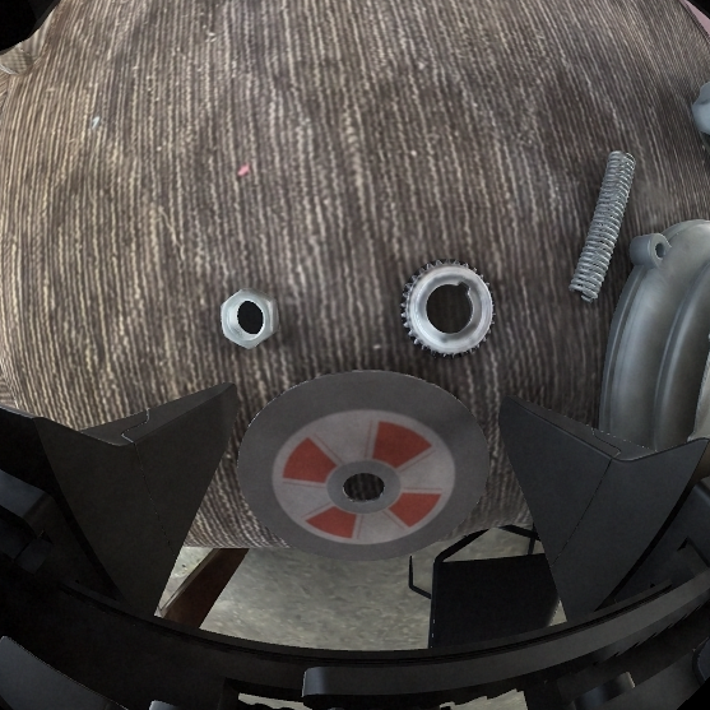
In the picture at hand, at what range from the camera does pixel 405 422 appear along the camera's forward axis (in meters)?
0.116

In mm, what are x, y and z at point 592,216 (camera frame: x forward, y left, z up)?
(110, -97, 54)

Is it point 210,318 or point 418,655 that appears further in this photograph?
point 210,318

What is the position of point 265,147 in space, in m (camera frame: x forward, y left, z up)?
(0.109, 0.033, 0.077)

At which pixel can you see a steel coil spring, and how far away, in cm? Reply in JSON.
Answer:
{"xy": [618, 182], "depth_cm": 9.4}

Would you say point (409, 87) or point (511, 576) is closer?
point (409, 87)

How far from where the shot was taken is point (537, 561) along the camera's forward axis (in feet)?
1.328

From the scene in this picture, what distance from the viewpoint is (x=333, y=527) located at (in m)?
0.135

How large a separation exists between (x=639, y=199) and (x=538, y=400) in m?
0.102

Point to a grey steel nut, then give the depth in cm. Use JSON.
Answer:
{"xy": [251, 315], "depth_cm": 12.2}

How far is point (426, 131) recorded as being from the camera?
109 mm

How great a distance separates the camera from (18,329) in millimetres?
101

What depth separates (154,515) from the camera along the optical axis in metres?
0.061

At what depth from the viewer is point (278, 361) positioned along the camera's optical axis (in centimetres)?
12.5

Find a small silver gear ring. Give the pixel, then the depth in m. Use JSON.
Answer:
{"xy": [456, 306], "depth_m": 0.115}

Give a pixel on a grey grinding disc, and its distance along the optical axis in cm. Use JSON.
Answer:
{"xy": [383, 425], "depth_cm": 11.6}

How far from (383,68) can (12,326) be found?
19.4 centimetres

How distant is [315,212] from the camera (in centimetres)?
11.3

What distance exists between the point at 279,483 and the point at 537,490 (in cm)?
9.1

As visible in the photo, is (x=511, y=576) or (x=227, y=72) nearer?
(x=227, y=72)
